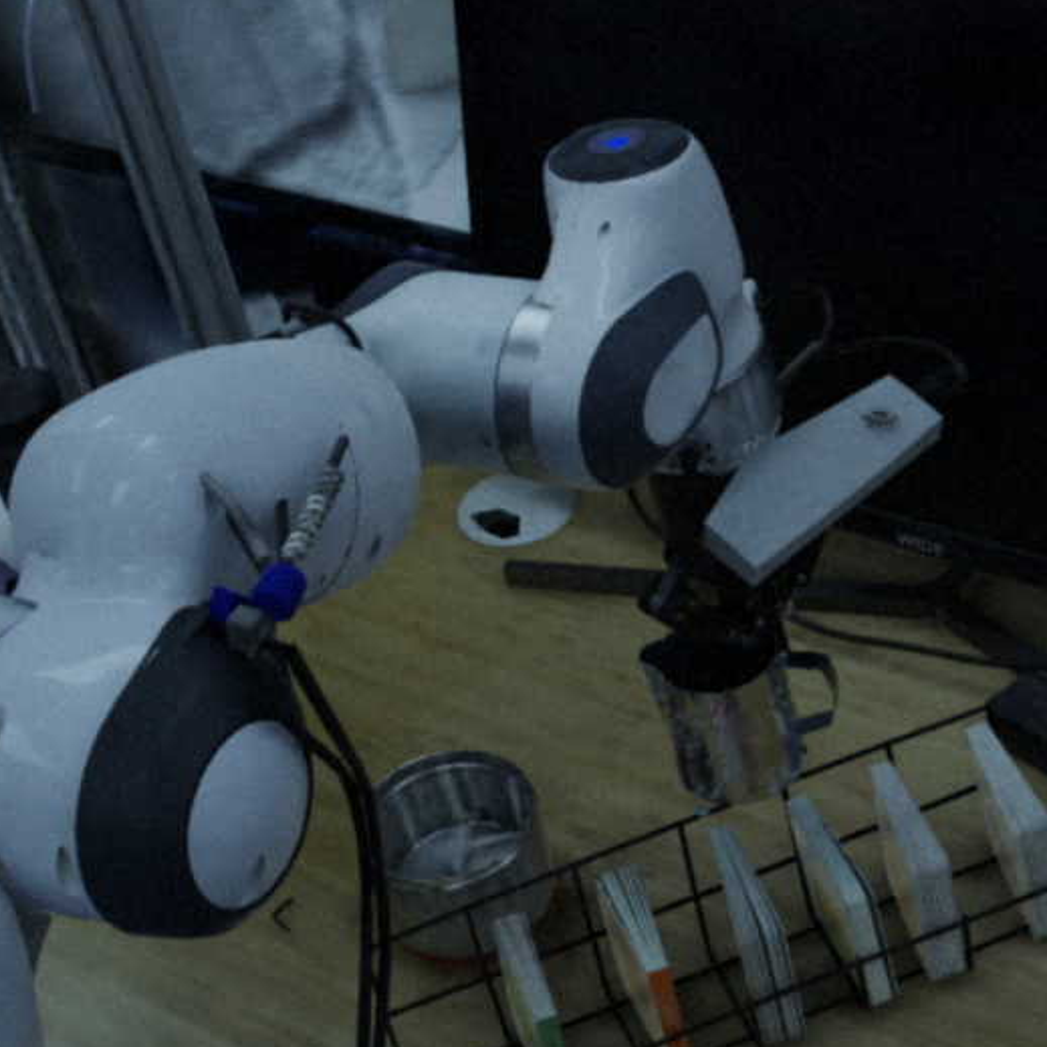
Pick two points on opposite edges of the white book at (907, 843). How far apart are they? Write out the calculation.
Actual size ~ 10.2 cm
Opposite edges: (877, 764), (940, 927)
Size in pixels = sqrt((940 - 877)**2 + (927 - 764)**2) = 175 px
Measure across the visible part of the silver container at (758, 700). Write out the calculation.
Actual size ~ 9.9 cm
Opposite edges: (667, 731), (837, 675)
Size in pixels = sqrt((837 - 667)**2 + (731 - 675)**2) = 179 px
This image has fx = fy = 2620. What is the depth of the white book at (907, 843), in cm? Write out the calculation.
Distance from the camera = focal length * actual size / size in pixels = 2620 * 10.2 / 175 = 152.7 cm
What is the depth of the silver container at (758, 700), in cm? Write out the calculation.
Distance from the camera = focal length * actual size / size in pixels = 2620 * 9.9 / 179 = 144.9 cm
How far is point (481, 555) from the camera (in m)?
1.945
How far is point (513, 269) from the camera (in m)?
1.854
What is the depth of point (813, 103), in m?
1.619
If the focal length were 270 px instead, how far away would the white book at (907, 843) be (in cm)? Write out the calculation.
Distance from the camera = focal length * actual size / size in pixels = 270 * 10.2 / 175 = 15.7 cm
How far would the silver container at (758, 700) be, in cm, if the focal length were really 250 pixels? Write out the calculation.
Distance from the camera = focal length * actual size / size in pixels = 250 * 9.9 / 179 = 13.8 cm
